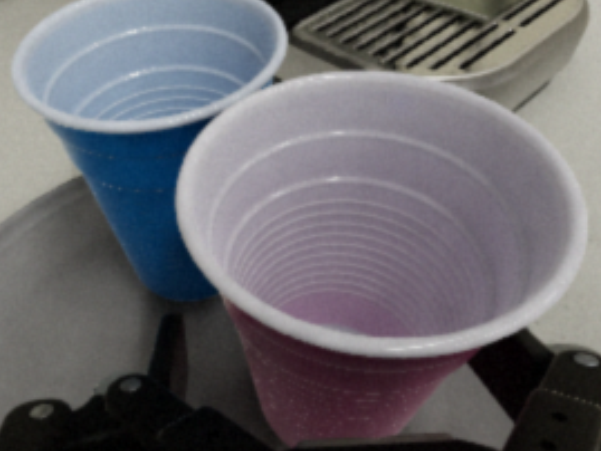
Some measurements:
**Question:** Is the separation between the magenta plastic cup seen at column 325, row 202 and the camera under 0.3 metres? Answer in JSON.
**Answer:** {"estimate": true}

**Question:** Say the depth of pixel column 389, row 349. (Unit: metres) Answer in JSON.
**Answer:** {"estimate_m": 0.095}

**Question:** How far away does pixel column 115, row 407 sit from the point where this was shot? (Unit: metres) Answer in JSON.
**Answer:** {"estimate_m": 0.105}

